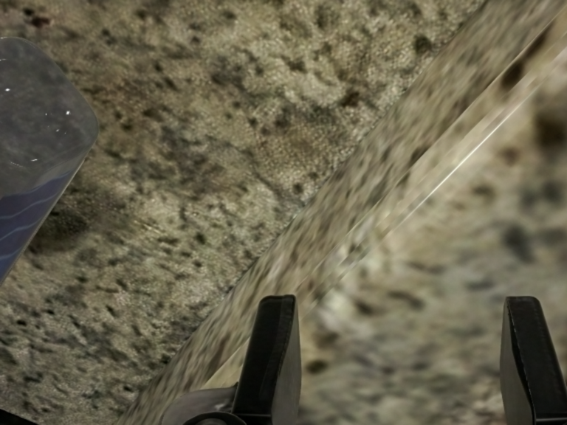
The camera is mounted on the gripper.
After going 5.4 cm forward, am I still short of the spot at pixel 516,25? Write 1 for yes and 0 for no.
1
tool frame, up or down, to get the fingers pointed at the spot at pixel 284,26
up
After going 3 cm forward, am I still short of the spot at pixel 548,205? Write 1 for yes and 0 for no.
1
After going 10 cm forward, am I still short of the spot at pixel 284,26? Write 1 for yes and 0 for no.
1
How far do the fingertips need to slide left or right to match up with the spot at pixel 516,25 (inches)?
right by 1.8
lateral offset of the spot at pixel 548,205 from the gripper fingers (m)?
right by 0.048
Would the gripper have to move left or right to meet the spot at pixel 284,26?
left
